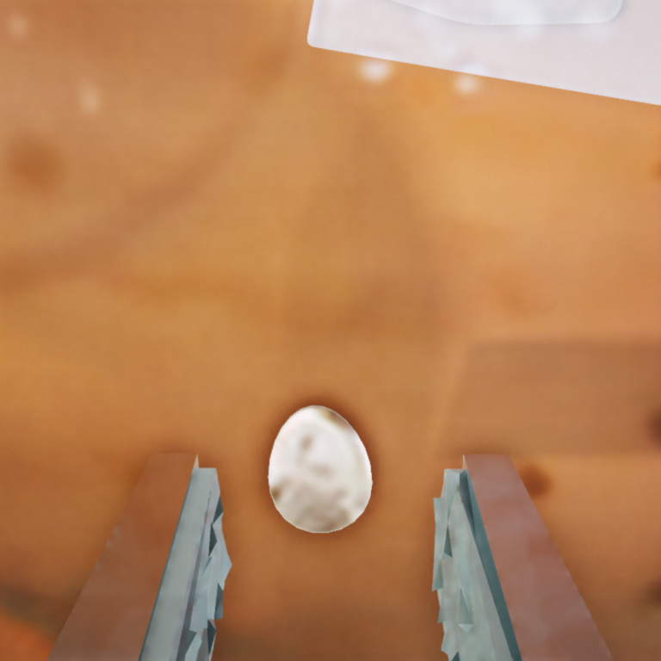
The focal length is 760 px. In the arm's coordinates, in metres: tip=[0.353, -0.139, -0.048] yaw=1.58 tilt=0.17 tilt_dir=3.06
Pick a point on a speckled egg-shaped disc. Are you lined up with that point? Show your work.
Speckled egg-shaped disc: pixel (306, 453)
Where the gripper would land: (328, 438)
Gap right in the image ≈ -0.002 m
Gap up in the image ≈ -0.002 m
Image right, in the arm's axes = (cos(yaw), sin(yaw)) = (cos(1.58), sin(1.58)) = (-0.009, 1.000)
Image up, in the arm's axes = (-sin(yaw), cos(yaw)) = (-1.000, -0.009)
Move = gap right · image right + gap up · image up = -0.002 · (-0.009, 1.000) + (-0.002) · (-1.000, -0.009) = (0.002, -0.002) m
New position = tip + move = (0.353, -0.139) + (0.002, -0.002) = (0.355, -0.141) m
Length of the move = √(0.002² + (-0.002)²) = 0.003 m
Lined up (within 0.02 m)? 0.003 < 0.02, so yes
